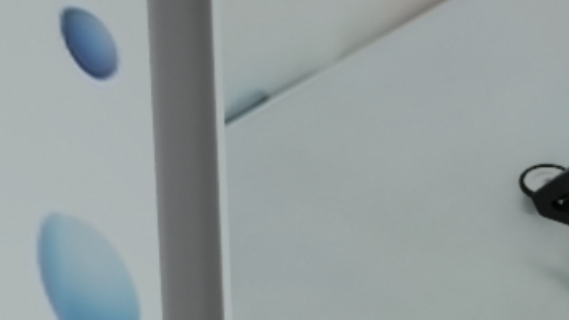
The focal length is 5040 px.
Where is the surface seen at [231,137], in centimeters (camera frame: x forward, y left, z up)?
(304.8, 3.2, 1.4)

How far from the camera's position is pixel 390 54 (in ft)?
10.20

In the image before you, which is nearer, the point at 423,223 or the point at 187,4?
the point at 187,4

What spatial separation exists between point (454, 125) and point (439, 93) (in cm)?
3.4

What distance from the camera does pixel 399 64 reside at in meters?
3.10

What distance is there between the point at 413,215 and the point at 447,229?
2.5cm

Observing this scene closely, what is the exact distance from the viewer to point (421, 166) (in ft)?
9.91

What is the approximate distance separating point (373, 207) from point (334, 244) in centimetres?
4.2

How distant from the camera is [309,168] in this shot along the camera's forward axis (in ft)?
9.92

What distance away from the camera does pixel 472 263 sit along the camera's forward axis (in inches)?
116.04

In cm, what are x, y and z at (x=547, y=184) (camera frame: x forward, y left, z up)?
(289.7, -15.1, -1.4)

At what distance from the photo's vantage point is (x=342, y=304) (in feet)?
9.58

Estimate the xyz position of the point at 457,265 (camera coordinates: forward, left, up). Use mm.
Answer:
(2947, -101, -62)

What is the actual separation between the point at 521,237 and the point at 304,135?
16.3 cm

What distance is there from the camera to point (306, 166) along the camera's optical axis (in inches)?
119.04

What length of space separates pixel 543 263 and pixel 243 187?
0.631 ft

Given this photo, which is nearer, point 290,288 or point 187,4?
point 187,4

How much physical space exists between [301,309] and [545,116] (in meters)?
0.23

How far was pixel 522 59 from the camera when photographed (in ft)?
10.18

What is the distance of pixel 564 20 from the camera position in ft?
10.28
